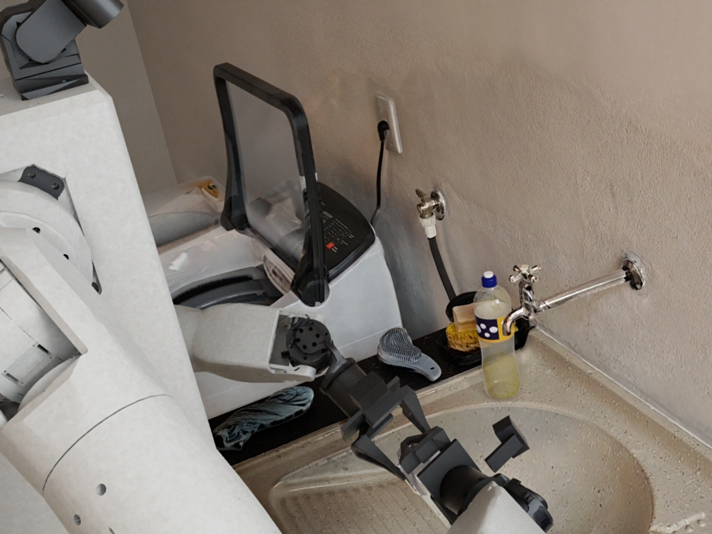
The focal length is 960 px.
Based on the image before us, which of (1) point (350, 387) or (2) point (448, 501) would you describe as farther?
(1) point (350, 387)

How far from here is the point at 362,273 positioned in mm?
1975

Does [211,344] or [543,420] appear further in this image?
[543,420]

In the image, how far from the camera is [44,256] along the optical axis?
2.336 feet

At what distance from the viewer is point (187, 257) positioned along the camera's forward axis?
7.636 ft

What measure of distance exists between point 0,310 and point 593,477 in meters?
1.083

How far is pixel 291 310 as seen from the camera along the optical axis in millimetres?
1337

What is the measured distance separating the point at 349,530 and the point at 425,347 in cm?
43.4

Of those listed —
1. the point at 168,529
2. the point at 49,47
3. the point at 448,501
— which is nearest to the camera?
the point at 168,529

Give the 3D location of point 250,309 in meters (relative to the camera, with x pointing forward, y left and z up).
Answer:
(1.335, 0.146, -0.059)

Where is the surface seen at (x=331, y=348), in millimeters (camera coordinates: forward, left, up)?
(1280, 33, -108)

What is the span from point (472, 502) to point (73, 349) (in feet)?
1.642

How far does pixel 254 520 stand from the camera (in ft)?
2.108

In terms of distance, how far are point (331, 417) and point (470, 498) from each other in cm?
55.5

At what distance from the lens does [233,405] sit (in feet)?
6.374

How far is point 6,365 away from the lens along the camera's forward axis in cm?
69.4

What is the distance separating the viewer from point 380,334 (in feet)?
6.681
